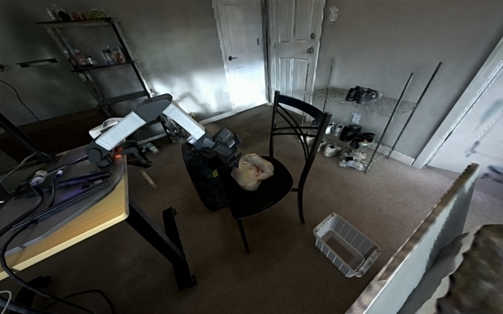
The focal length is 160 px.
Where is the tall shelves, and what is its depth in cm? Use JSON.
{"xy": [116, 24], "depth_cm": 157.8}
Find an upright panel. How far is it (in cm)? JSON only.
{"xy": [423, 250], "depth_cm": 38.8}
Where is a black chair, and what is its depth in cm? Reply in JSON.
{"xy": [270, 196], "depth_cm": 89.5}
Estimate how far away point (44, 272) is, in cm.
114.7
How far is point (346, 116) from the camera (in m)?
2.019
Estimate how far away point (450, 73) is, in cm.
117.2
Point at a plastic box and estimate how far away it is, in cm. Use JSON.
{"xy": [349, 248], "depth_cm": 105.8}
